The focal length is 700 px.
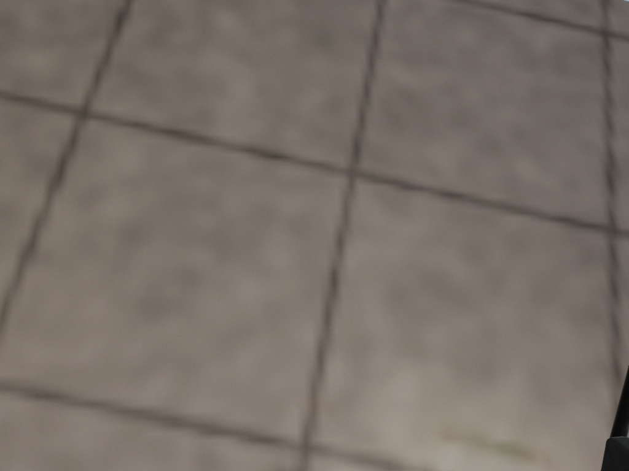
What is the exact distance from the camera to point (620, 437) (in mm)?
105

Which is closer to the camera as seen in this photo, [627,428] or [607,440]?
[607,440]

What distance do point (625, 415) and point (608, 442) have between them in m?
0.274

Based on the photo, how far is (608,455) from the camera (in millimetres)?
107

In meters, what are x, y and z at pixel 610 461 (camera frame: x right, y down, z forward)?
(0.045, 0.034, 0.106)

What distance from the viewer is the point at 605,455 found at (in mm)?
108

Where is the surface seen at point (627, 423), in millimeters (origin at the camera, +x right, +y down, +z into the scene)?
(157, 94, 353)

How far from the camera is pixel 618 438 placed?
0.105 meters

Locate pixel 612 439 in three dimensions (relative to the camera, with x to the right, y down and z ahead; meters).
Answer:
(0.045, 0.031, 0.105)

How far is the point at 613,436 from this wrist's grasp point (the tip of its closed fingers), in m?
0.301

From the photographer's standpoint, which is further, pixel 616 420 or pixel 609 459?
pixel 616 420

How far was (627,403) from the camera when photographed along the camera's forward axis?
0.346 meters

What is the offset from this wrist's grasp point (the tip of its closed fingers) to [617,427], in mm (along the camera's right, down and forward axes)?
(153, 58, 246)

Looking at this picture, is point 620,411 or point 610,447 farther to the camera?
point 620,411

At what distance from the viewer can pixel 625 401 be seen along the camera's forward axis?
346 mm

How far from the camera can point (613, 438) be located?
10.5 centimetres

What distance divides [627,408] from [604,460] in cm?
26.8

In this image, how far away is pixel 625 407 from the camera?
348 millimetres

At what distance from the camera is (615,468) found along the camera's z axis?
10.5 centimetres
